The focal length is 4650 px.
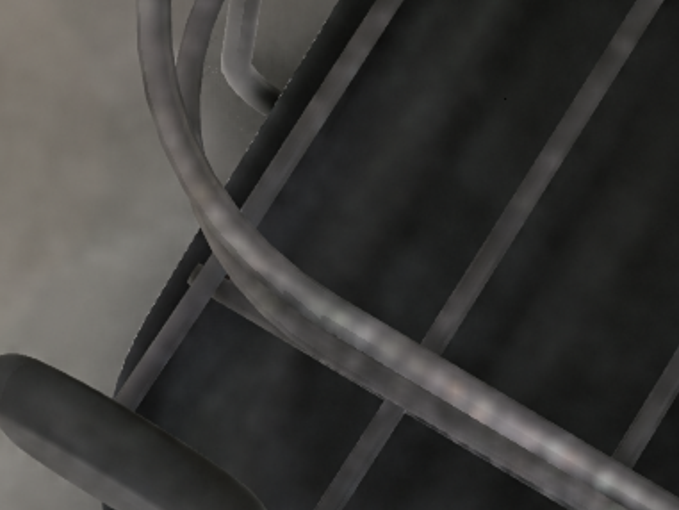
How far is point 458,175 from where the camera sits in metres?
0.665

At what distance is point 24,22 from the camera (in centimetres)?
69.6

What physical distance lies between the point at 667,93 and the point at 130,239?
8.2 centimetres

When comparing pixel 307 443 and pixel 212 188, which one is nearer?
pixel 212 188

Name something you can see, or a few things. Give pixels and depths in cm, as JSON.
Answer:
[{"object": "dish rack", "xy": [31, 398], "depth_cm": 53.7}]

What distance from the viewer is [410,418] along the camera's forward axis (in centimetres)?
65.5

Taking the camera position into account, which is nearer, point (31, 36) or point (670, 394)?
point (670, 394)

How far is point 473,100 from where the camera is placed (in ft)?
2.192

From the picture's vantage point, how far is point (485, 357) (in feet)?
2.158

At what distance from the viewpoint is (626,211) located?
0.665 meters

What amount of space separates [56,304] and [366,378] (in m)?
0.102

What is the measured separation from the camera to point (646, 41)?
0.673 metres

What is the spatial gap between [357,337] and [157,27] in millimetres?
46

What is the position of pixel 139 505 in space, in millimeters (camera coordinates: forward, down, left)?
(547, 29, 23)

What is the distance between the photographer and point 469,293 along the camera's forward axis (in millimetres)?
632

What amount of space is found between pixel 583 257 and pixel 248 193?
0.049m

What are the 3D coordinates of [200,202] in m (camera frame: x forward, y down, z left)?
(0.562, -0.006, 0.017)
